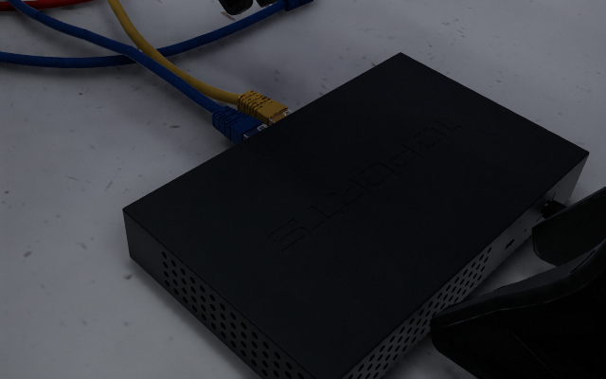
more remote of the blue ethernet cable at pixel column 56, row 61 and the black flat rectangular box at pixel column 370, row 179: the blue ethernet cable
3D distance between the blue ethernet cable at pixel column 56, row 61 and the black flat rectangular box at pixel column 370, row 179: 7 inches
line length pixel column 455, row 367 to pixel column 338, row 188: 3 inches
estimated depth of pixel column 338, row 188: 10 inches
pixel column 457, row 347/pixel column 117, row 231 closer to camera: pixel column 457, row 347
